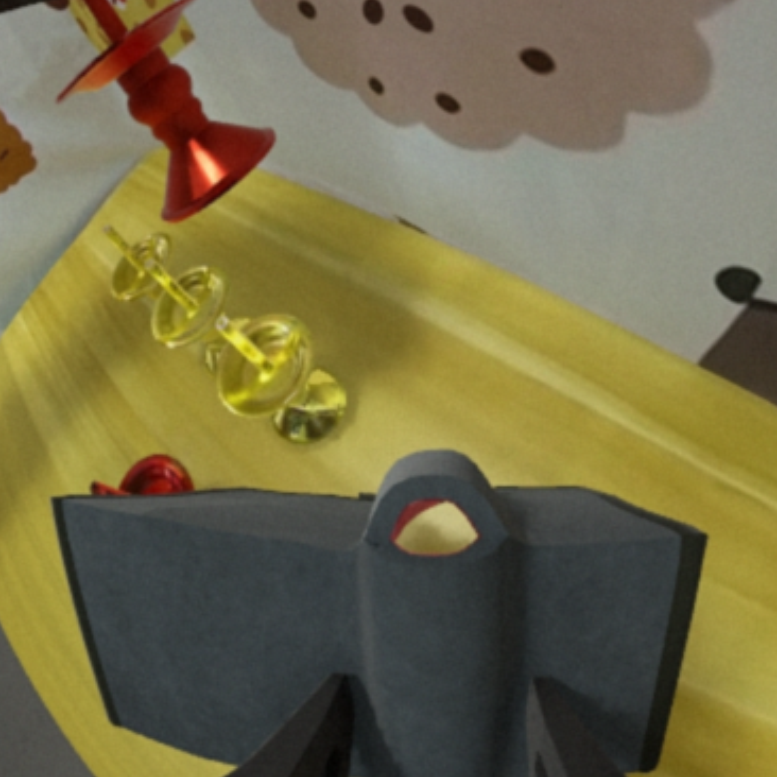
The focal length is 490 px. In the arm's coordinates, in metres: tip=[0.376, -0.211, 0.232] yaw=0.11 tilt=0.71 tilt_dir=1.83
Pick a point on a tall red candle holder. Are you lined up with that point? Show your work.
Tall red candle holder: pixel (194, 173)
Where the gripper would land if it went straight down: (495, 620)
Gap right in the image ≈ -0.104 m
Gap up in the image ≈ 0.165 m
Image right, in the arm's axes = (cos(yaw), sin(yaw)) = (cos(0.11), sin(0.11)) = (0.994, 0.110)
Image up, in the arm's axes = (-sin(yaw), cos(yaw)) = (-0.110, 0.994)
Move = gap right * image right + gap up * image up = -0.104 * (0.994, 0.110) + 0.165 * (-0.110, 0.994) = (-0.122, 0.153) m
New position = tip + move = (0.376, -0.211) + (-0.122, 0.153) = (0.254, -0.058) m
Length of the move = sqrt((-0.122)^2 + 0.153^2) = 0.196 m
Lined up (within 0.02 m)? 0.196 >= 0.02, so no
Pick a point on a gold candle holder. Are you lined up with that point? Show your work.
Gold candle holder: pixel (274, 355)
Where the gripper would land if it went straight down: (495, 620)
Gap right in the image ≈ -0.135 m
Gap up in the image ≈ 0.161 m
Image right, in the arm's axes = (cos(yaw), sin(yaw)) = (cos(0.11), sin(0.11)) = (0.994, 0.110)
Image up, in the arm's axes = (-sin(yaw), cos(yaw)) = (-0.110, 0.994)
Move = gap right * image right + gap up * image up = -0.135 * (0.994, 0.110) + 0.161 * (-0.110, 0.994) = (-0.152, 0.145) m
New position = tip + move = (0.376, -0.211) + (-0.152, 0.145) = (0.224, -0.066) m
Length of the move = sqrt((-0.152)^2 + 0.145^2) = 0.210 m
Lined up (within 0.02 m)? 0.210 >= 0.02, so no
